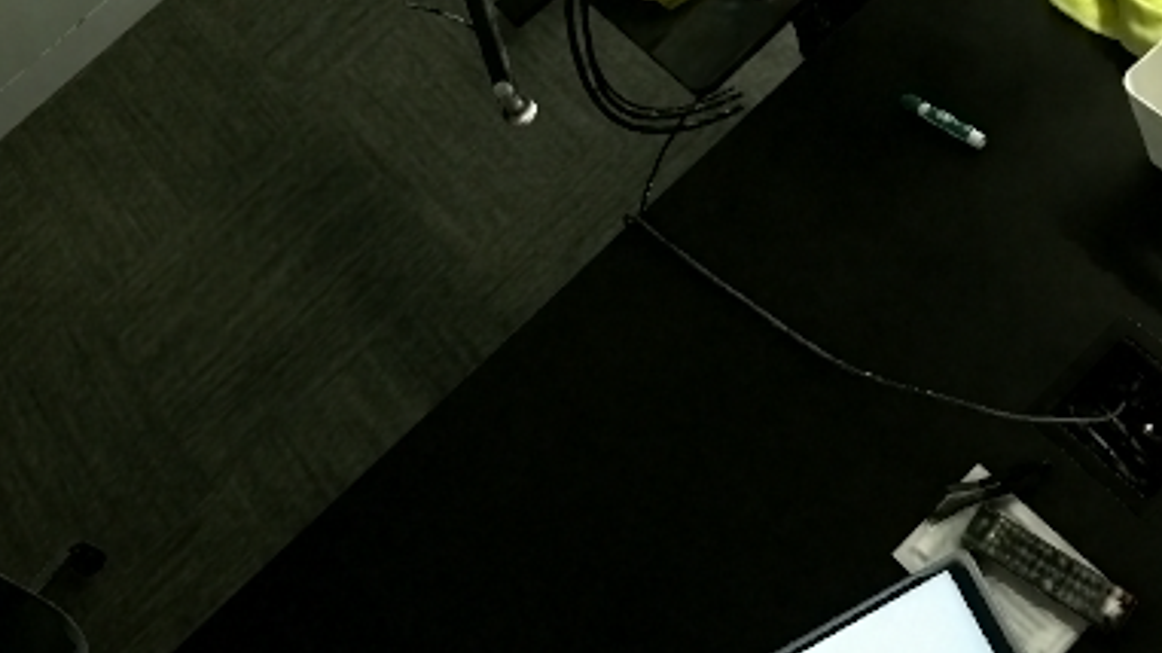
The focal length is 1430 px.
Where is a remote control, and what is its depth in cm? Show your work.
Pixel: (986, 538)
Edge pixels: (969, 520), (1127, 619)
Apparent size = √((1127 - 969)² + (619 - 520)²) = 186 px
Physical size ≈ 17.5 cm
Depth = focal length × physical size / apparent size = 1430 × 17.5 / 186 = 134.5 cm
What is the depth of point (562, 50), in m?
2.98
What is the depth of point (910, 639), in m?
1.39
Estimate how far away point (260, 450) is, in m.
2.71
